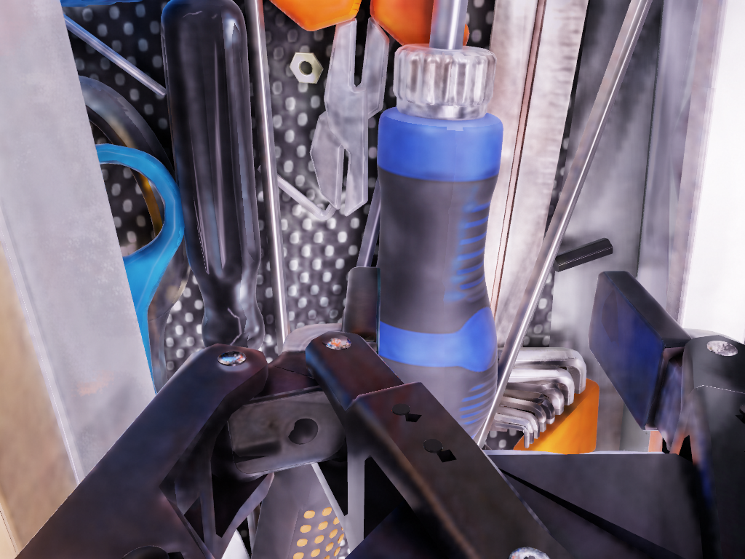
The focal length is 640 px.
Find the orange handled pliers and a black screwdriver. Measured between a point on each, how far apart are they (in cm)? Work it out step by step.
Orange handled pliers: at (398, 20), depth ≈ 16.9 cm
Black screwdriver: at (208, 105), depth ≈ 16.8 cm
Gap in the image plane ≈ 5.5 cm
Depth gap = 16.9 − 16.8 = 0.1 cm
Total distance = √(gap in the image plane² + depth gap²) = √(5.5² + 0.1²) = 5.5 cm
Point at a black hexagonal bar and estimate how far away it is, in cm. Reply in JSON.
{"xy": [563, 261], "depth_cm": 20.3}
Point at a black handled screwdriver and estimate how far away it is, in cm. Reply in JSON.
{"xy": [258, 31], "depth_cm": 17.2}
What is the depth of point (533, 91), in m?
0.180
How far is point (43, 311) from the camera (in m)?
0.108
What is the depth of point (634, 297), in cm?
14.2
